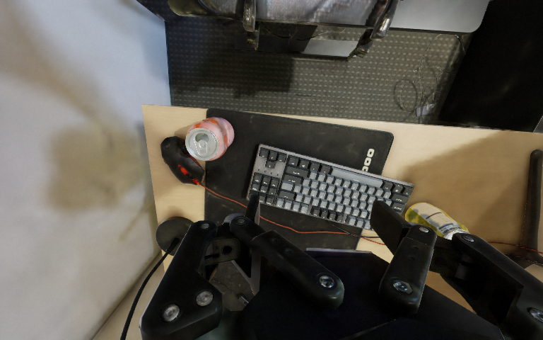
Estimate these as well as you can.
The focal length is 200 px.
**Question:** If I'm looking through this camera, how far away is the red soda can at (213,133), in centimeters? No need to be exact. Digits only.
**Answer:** 32

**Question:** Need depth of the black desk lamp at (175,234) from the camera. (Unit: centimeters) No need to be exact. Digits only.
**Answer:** 51

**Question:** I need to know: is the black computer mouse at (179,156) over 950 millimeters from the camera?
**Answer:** No.

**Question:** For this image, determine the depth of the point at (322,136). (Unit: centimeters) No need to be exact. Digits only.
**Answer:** 43

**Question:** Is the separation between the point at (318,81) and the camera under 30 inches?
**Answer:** No.

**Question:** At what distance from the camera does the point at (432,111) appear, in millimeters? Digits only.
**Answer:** 1135

